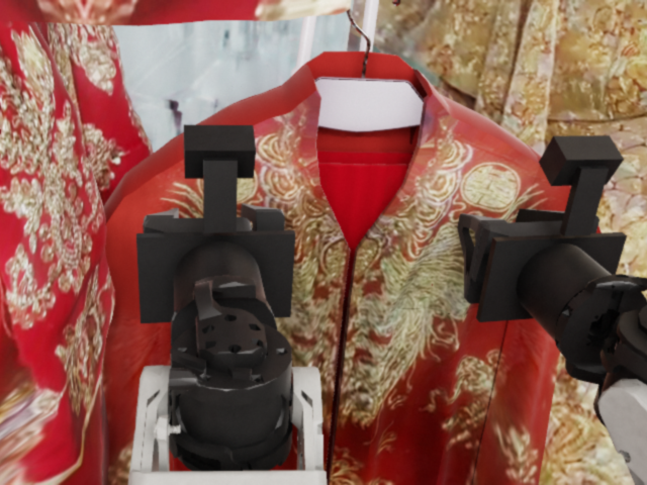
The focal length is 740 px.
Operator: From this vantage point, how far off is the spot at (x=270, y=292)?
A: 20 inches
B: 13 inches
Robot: A: 20 inches
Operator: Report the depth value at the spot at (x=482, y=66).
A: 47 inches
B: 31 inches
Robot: B: 31 inches
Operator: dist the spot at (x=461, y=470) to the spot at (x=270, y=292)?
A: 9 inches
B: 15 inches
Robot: B: 15 inches
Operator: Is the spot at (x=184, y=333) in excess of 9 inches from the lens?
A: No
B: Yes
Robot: B: Yes
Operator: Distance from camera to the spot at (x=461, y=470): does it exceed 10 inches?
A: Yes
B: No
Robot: A: Yes
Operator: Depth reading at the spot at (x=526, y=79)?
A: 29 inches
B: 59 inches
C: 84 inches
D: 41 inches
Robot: A: 29 inches
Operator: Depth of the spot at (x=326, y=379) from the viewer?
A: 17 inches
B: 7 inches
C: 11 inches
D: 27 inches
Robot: D: 27 inches
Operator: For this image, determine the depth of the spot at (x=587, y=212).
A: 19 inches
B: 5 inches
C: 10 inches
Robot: A: 19 inches
